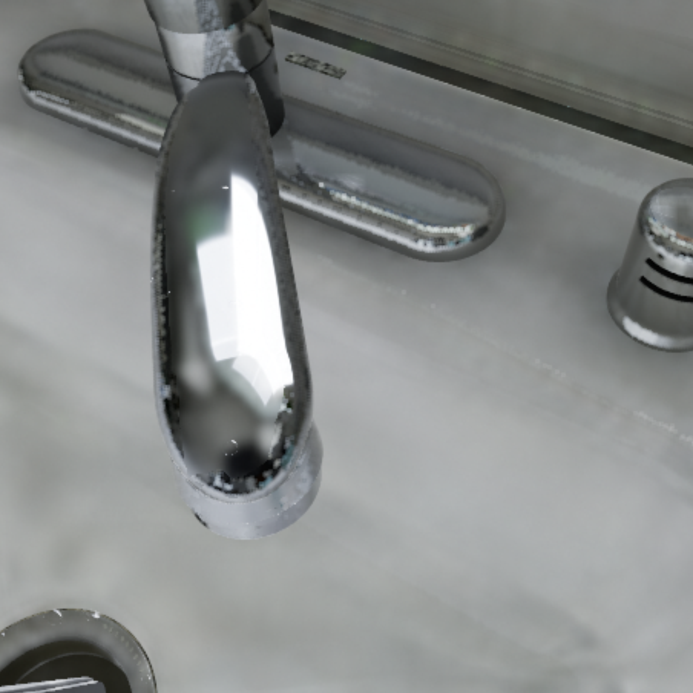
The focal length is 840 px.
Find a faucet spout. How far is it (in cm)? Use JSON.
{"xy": [221, 430], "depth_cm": 13.2}
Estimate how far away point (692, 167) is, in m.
0.37
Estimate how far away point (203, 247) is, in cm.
15.7
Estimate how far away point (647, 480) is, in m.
0.31
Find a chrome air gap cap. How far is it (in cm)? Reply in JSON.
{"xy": [661, 290], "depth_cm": 29.7}
